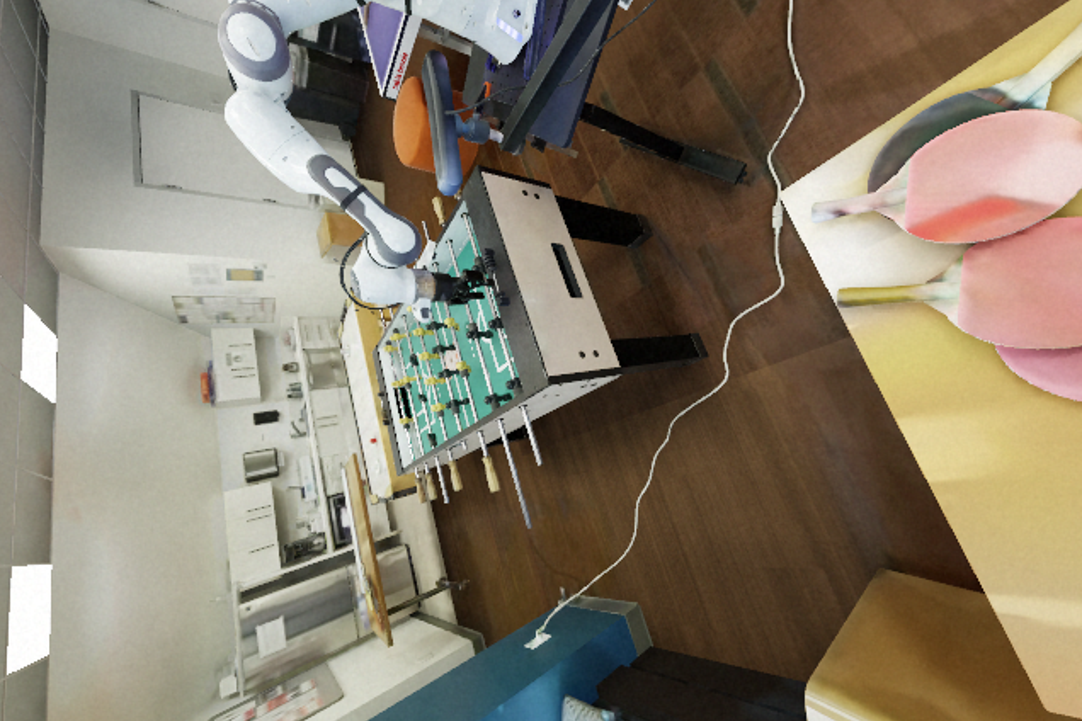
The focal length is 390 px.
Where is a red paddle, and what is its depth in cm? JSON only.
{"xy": [1077, 257], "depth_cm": 40.8}
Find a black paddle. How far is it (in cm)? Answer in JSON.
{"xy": [989, 104], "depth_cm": 45.4}
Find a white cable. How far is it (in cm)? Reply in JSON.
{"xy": [776, 215], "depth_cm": 129.6}
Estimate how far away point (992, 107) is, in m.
0.453
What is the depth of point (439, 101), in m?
0.499
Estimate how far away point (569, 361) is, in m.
1.083
